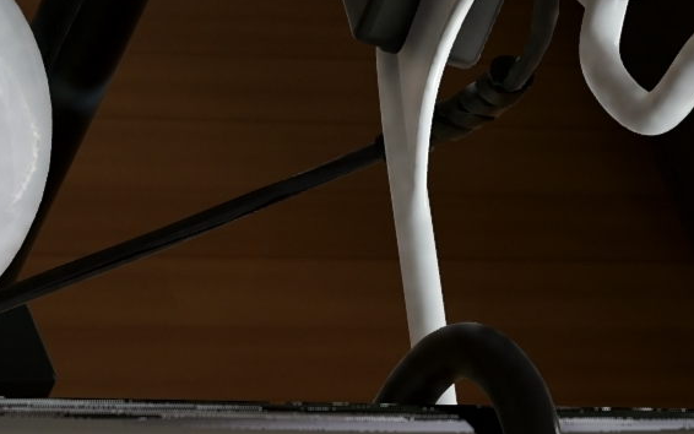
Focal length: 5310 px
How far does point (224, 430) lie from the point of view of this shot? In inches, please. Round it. 21 inches
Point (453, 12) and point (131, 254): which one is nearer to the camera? point (453, 12)
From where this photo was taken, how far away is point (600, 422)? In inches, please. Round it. 21 inches
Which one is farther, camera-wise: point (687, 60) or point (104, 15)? point (104, 15)
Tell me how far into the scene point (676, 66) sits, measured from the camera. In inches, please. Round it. 29 inches
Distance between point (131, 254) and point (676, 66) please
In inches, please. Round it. 29 inches
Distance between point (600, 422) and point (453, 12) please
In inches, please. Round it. 11 inches
